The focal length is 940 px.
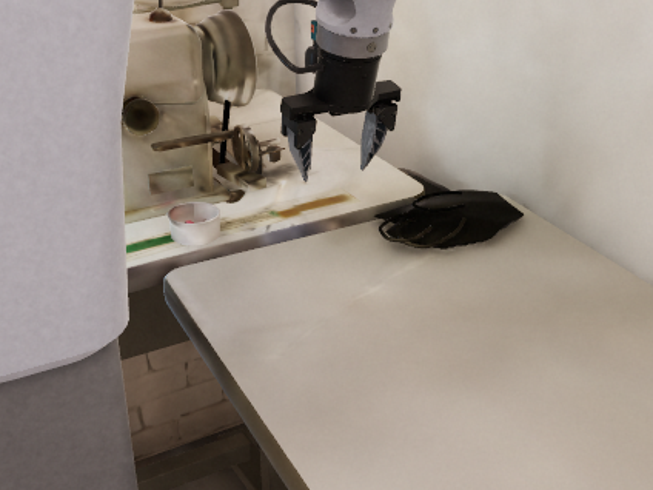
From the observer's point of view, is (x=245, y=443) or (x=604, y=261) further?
(x=245, y=443)

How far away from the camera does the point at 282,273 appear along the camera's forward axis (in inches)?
42.50

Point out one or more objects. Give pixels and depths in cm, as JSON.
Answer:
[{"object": "bobbin winder", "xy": [245, 161], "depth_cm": 127.6}, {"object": "dark sewing machine dial", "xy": [137, 116], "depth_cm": 114.2}, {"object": "round cup", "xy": [200, 225], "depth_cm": 110.2}]

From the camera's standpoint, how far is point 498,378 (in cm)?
89.3

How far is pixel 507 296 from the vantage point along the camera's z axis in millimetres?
1031

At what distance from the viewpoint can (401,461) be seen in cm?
78.7

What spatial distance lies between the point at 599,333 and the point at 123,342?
78.8 cm

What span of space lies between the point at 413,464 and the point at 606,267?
0.43 m

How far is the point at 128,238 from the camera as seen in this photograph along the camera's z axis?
3.720 ft

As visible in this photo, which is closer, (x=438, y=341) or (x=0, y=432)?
(x=0, y=432)

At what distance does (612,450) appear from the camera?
79.7cm

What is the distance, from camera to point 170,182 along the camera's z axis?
1216 millimetres

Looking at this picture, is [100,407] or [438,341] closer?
[100,407]

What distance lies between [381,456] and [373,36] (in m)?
0.43

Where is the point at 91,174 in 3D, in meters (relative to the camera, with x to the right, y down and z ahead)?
(-0.149, -0.044, 0.604)

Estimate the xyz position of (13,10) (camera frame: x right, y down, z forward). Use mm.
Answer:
(-174, -131, 536)

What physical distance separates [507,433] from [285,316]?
28.3 cm

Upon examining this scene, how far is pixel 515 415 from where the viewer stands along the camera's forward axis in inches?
33.15
